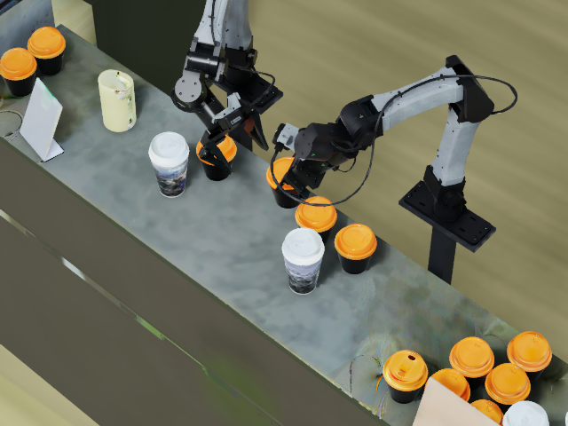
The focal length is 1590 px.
I'd like to know which is nearer the camera: the surface at 48,19 or the tall cup at 299,274. Answer in a sentence.
Between the surface at 48,19 and the tall cup at 299,274, the one that comes first in depth is the tall cup at 299,274.
Along the optical axis, what's the offset from the surface at 488,421 to the white sign stand at 48,109? Answer in a sentence.
The depth gap between the surface at 488,421 and the farther white sign stand at 48,109 is 0.54 metres.
How much distance separates the camera from the surface at 398,367? Answer in a sentence.
The scene depth at the surface at 398,367 is 3.16 metres.
What depth does the camera see the surface at 453,385 at? Answer in a sentence.
In this image, the depth of the surface at 453,385 is roughly 3.14 metres.
please estimate depth for the surface at 328,216
Answer in a sentence.
In camera coordinates, the surface at 328,216 has a depth of 3.40 metres.
distance from camera to the surface at 54,127? Answer in a sentence.
Looking through the camera, the surface at 54,127 is about 3.56 metres away.
